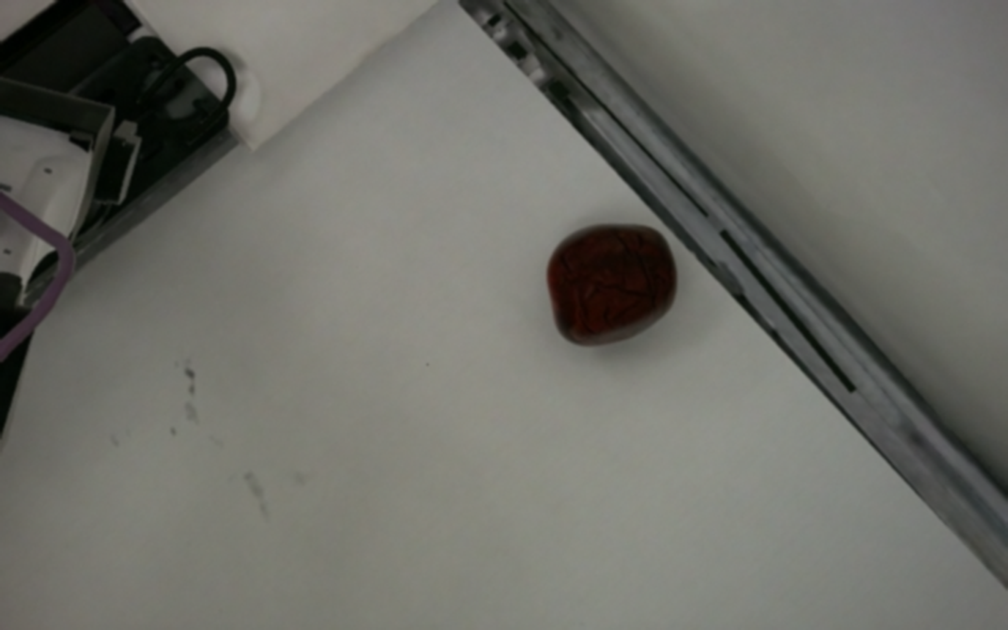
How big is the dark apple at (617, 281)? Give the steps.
Physical span ~ 6.9 cm
Edges: (549, 294), (677, 270)
Apparent span = sqrt((677 - 549)**2 + (294 - 270)**2) = 130 px
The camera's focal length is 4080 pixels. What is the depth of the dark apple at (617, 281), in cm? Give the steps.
Depth = focal length * physical span / apparent span = 4080 * 6.9 / 130 = 216.6 cm
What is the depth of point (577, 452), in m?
2.156
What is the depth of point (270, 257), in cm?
217.0
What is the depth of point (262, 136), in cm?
217.8
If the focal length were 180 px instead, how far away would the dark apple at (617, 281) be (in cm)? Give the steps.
Depth = focal length * physical span / apparent span = 180 * 6.9 / 130 = 9.6 cm
